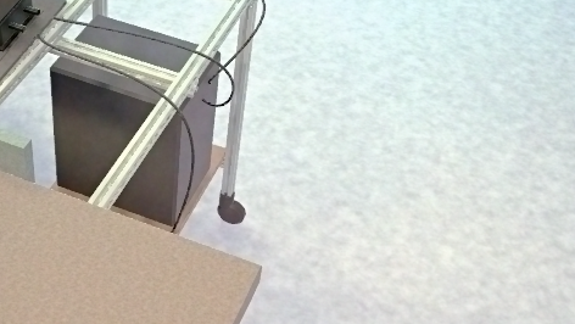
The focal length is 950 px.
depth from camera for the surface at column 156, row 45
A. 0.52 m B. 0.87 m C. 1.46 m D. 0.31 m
C
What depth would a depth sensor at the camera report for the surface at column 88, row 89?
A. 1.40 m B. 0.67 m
A
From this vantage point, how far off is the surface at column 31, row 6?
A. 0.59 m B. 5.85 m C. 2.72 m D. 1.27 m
D
